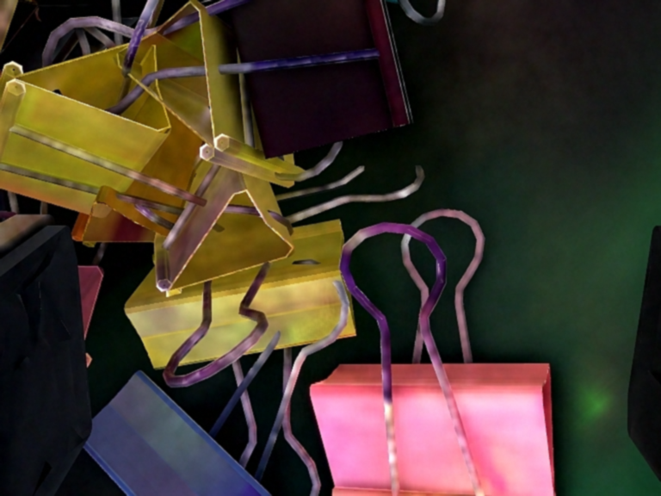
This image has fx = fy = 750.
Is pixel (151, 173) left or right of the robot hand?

left

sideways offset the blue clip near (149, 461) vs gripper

left: 3.9 cm

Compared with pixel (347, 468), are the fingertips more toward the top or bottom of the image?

top

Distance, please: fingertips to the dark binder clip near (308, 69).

6.5 cm

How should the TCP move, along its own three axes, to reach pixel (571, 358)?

right: 4.3 cm, then down: 3.1 cm, then forward: 5.9 cm

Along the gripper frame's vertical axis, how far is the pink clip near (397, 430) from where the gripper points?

down: 4.1 cm

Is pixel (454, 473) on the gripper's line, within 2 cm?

no

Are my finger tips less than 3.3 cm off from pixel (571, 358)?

no

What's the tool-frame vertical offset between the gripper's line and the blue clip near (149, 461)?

down: 5.0 cm

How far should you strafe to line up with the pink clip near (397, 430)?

right: 0.9 cm

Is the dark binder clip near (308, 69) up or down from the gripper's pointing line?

up

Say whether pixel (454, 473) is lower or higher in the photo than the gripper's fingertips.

lower

